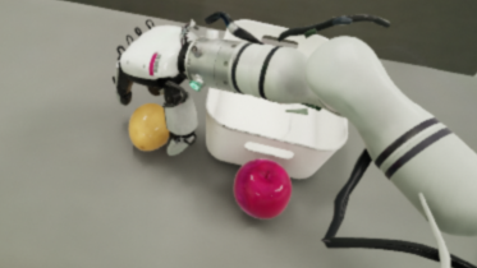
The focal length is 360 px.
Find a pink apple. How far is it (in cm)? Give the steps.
Pixel: (256, 197)
Opposite edges: (262, 158), (262, 219)
Apparent size = 219 - 158 = 61 px
Physical size ≈ 8.2 cm
Depth = focal length × physical size / apparent size = 360 × 8.2 / 61 = 48.4 cm
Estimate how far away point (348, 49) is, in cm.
28.7
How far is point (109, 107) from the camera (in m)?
0.609
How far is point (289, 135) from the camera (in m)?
0.609
